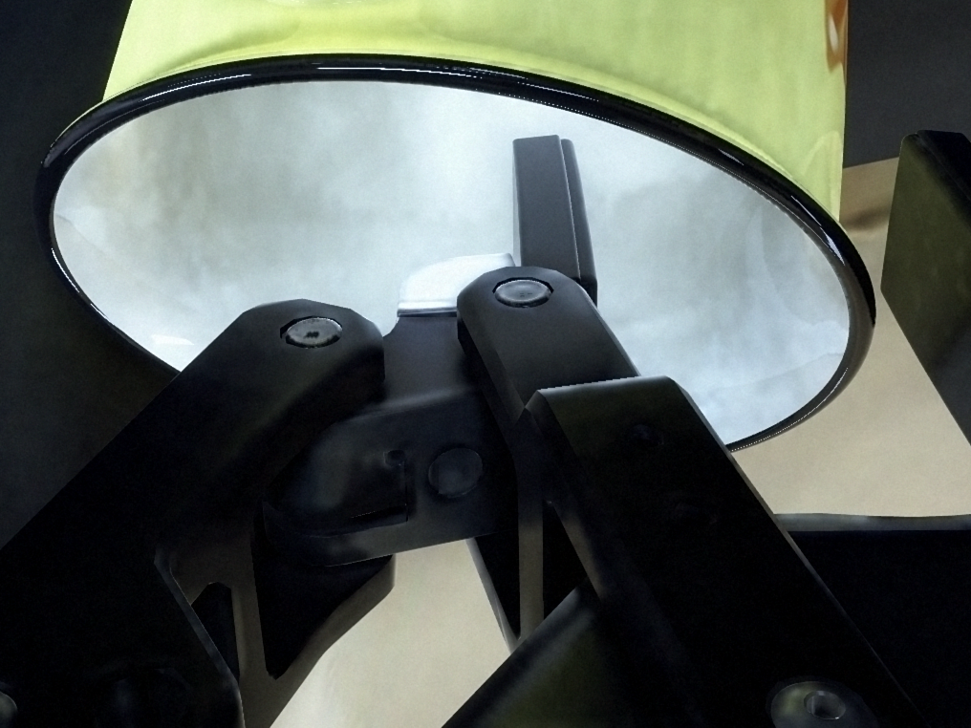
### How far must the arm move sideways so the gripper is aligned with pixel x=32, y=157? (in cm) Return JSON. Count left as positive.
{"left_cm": 9.4}

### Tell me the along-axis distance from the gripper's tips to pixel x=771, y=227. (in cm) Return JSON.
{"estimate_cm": 0.8}

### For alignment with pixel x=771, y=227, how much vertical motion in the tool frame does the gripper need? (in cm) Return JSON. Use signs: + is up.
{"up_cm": -0.6}

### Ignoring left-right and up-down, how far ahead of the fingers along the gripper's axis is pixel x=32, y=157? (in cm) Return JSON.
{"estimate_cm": 3.4}

